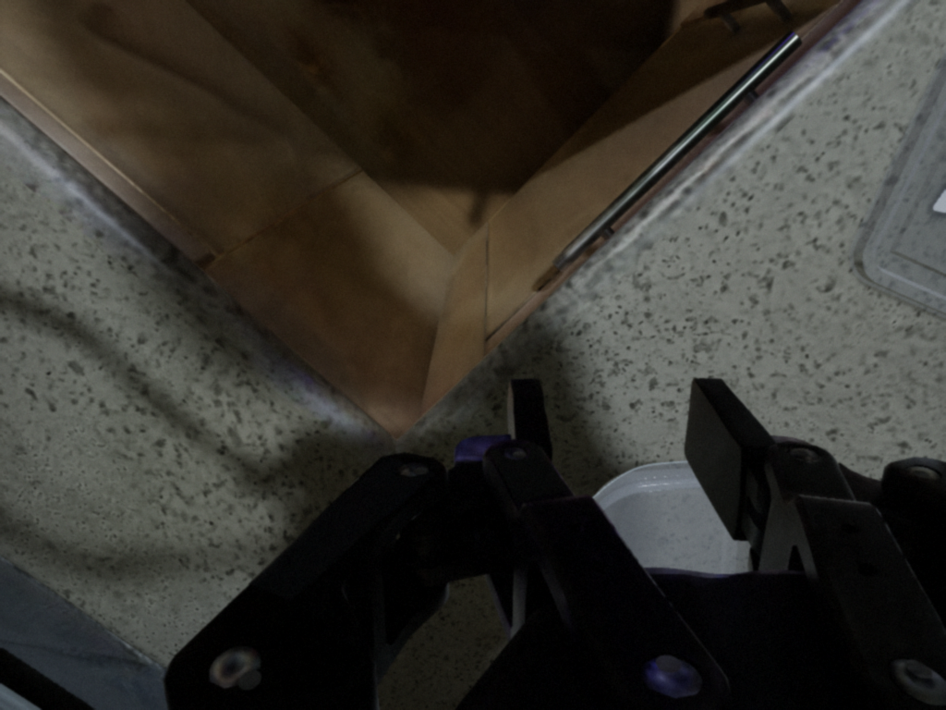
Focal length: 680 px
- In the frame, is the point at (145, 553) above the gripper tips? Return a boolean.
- False
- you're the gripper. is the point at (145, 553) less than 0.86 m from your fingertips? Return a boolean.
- True
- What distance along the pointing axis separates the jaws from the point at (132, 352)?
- ~25.6 cm
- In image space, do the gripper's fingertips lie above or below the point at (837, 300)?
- Below
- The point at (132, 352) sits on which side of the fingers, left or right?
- Left
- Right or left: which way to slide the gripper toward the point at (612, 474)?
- Right
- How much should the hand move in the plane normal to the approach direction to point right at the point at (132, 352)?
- 25.7 cm to the left, then 7.7 cm down
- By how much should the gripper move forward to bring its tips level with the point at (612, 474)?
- ~25.3 cm
